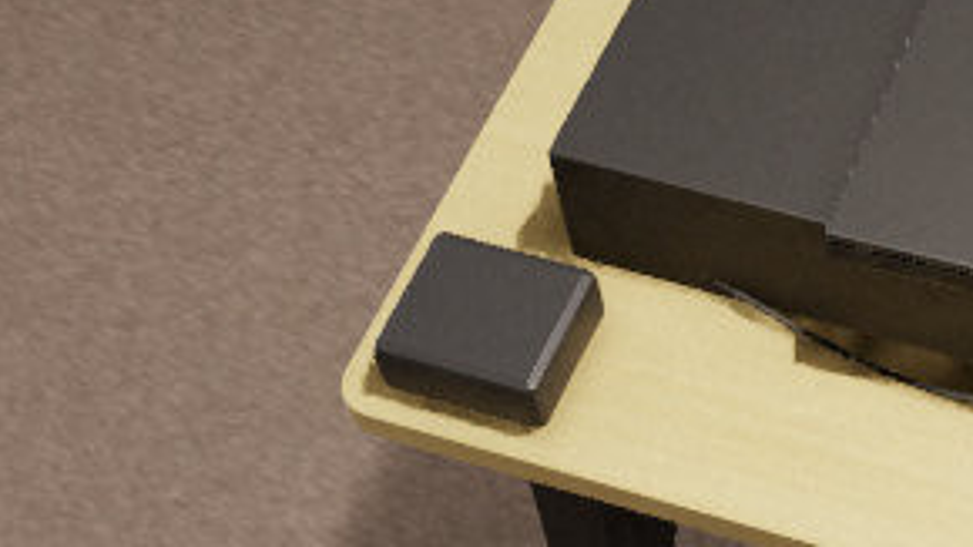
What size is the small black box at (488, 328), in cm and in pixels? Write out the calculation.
True size ~ 11.5 cm
Opposite edges: (396, 302), (582, 355)
Size in the image = sqrt((582 - 396)**2 + (355 - 302)**2) = 193 px
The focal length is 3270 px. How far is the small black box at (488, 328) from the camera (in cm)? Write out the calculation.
Depth = focal length * true size / size in the image = 3270 * 11.5 / 193 = 194.8 cm
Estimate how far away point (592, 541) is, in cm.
228.0
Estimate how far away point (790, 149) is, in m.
1.922
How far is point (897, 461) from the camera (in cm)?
189.3
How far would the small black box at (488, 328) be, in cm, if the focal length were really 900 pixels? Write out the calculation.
Depth = focal length * true size / size in the image = 900 * 11.5 / 193 = 53.6 cm
